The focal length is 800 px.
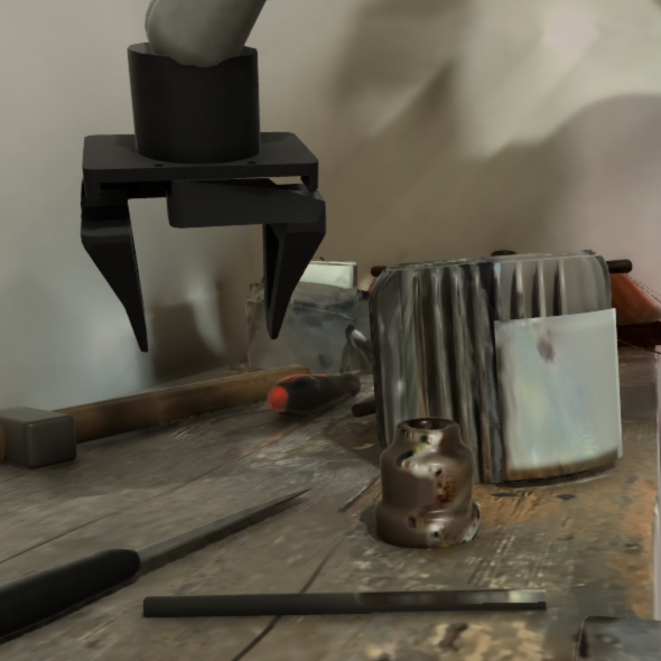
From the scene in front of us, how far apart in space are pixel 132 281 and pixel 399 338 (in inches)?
6.27

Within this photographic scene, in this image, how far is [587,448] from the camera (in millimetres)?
431

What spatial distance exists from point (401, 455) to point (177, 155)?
0.537ft

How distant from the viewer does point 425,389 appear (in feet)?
1.468

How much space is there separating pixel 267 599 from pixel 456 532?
3.71 inches

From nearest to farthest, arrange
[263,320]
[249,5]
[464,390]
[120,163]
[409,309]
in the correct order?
[249,5], [120,163], [464,390], [409,309], [263,320]

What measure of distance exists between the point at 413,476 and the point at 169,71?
0.655 ft

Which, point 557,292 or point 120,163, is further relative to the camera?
point 557,292

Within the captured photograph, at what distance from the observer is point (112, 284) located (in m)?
0.379

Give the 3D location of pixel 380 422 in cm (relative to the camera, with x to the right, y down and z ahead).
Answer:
(3.1, 5.6, 48.7)

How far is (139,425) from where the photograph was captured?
26.80 inches

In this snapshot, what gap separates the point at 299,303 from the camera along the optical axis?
0.866 m

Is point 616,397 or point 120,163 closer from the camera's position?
point 120,163

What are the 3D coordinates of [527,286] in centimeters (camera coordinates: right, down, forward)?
(10.7, -2.4, 42.7)

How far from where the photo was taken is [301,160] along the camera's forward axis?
14.63 inches

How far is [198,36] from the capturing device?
334 mm

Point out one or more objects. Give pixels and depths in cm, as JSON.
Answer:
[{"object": "thin dark bar", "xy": [360, 598], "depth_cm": 27.8}, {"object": "ribbed metal cylinder", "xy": [483, 340], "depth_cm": 42.9}, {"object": "knife", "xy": [74, 582], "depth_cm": 30.3}, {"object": "small stepped cylinder", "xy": [413, 496], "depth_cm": 34.3}, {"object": "hammer", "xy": [43, 430], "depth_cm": 59.1}]

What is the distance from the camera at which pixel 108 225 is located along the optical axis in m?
0.371
